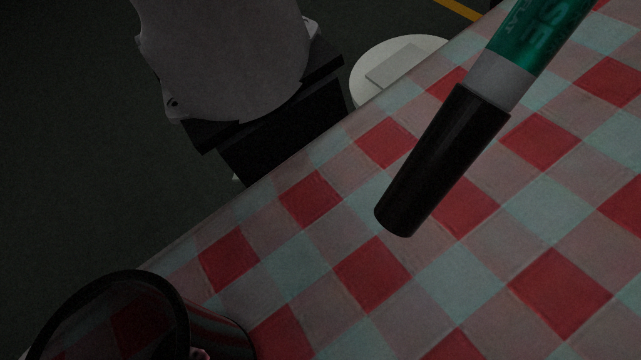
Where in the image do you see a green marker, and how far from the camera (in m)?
(491, 82), 0.093 m

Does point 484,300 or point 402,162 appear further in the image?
point 402,162

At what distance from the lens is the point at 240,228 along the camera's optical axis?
1.044 feet

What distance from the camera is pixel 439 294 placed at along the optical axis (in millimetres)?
252

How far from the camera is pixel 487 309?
9.47 inches

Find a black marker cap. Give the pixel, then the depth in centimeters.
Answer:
[414, 193], 10.7 centimeters

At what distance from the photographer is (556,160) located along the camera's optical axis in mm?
280

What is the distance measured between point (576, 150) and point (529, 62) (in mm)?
236

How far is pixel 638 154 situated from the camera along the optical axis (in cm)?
26.8

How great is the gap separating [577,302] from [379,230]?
0.128 m

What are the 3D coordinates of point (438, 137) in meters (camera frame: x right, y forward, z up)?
(0.031, 0.101, 0.011)

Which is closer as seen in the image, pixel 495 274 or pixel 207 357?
pixel 207 357

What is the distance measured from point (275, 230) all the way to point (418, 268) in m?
0.114

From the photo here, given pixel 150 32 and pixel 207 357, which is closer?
pixel 207 357

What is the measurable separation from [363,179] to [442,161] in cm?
21.2

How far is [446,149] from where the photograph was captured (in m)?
0.100

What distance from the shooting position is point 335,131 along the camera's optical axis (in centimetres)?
34.8

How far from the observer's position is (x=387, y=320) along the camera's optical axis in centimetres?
25.2

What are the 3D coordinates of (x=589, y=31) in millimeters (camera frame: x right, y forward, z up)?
(233, 335, 129)
